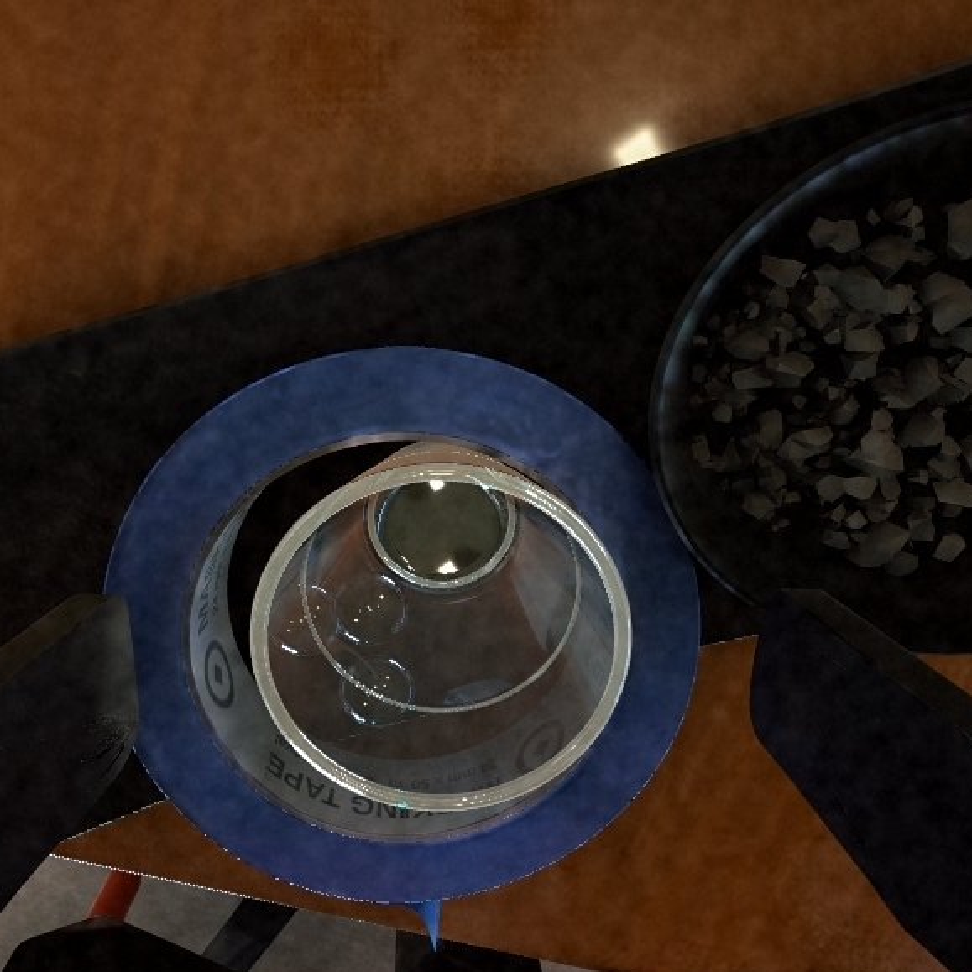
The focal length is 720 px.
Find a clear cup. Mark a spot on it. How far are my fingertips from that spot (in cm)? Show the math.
Where the fingertips would meet: pixel (446, 619), depth ≈ 11.1 cm
Clear cup: pixel (477, 623), depth ≈ 13.8 cm
Ahead = object depth − fingertip depth = 13.8 − 11.1 = 2.7 cm
Right of the fingertips ≈ 0.6 cm
Down from the fingertips ≈ 0.5 cm
Distance = √(ahead² + right² + down²) = √(2.7² + 0.6² + 0.5²) = 2.8 cm
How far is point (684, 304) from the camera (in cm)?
10.3
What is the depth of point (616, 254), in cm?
13.6
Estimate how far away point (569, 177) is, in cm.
14.4
